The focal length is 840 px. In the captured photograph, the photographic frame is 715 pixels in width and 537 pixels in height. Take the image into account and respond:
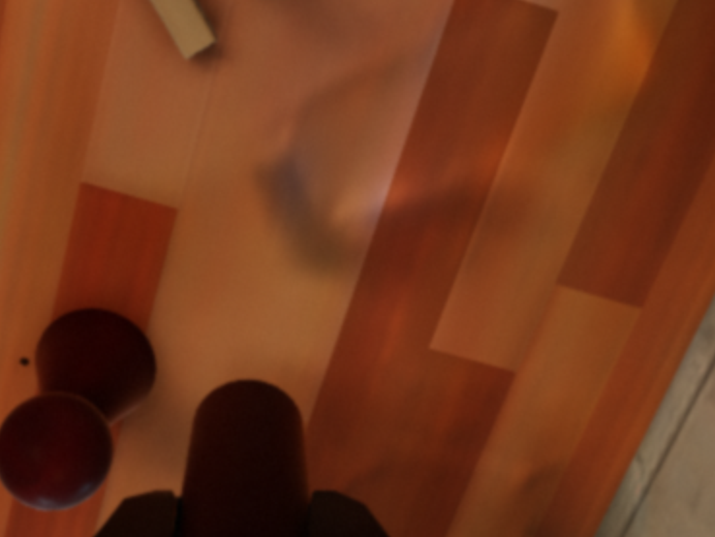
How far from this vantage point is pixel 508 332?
0.907 feet

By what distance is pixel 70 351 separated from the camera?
0.791ft

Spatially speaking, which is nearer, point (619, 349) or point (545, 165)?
point (545, 165)

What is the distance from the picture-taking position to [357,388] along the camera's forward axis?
0.277 m

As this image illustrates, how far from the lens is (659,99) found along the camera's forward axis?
0.849 feet

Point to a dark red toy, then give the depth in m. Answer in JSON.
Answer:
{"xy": [31, 444], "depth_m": 0.197}

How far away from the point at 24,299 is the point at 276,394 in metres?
0.109

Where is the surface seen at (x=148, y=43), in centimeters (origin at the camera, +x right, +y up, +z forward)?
(-6.0, 6.4, 23.9)

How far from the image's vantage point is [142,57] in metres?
0.239

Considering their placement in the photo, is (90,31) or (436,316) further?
(436,316)

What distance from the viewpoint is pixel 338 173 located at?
255 millimetres

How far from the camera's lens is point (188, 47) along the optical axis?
0.757ft

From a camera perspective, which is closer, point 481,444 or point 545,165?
point 545,165

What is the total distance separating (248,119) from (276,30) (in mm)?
26

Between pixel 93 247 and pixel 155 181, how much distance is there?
2.9 cm

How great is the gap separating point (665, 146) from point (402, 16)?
0.088 meters

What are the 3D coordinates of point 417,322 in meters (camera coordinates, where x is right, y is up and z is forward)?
(0.019, -0.018, 0.272)

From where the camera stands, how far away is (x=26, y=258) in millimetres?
253
